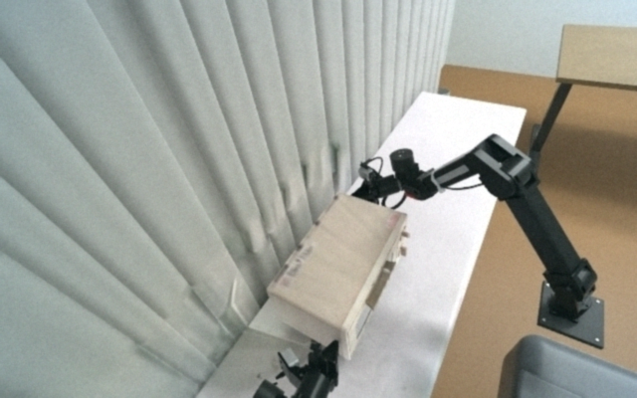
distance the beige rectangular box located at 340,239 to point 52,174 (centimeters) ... 58
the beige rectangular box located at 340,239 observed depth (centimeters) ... 80
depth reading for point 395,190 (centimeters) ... 92
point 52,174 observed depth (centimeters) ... 38
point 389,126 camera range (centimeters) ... 140
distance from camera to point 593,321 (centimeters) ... 70
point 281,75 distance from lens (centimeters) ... 68
